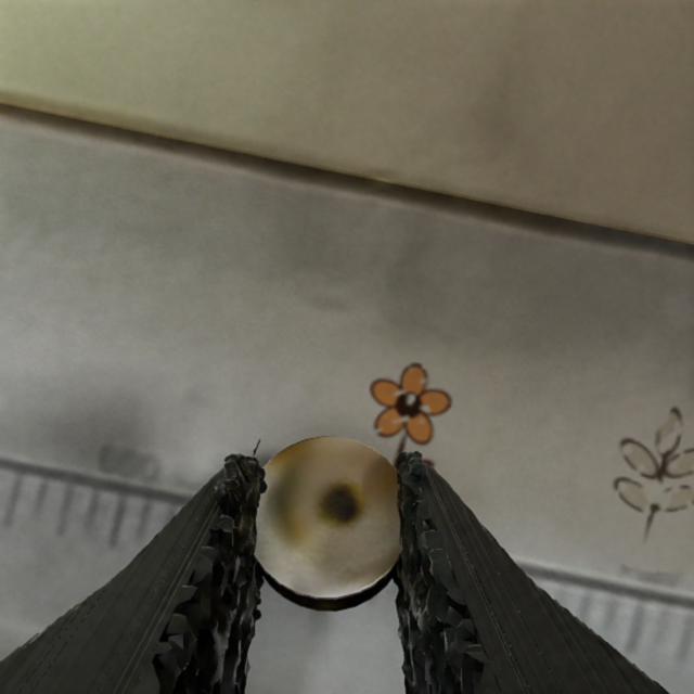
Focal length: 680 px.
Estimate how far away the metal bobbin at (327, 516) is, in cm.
9.7
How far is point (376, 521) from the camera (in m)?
0.10
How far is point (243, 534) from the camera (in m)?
0.08
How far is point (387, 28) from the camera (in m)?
0.13
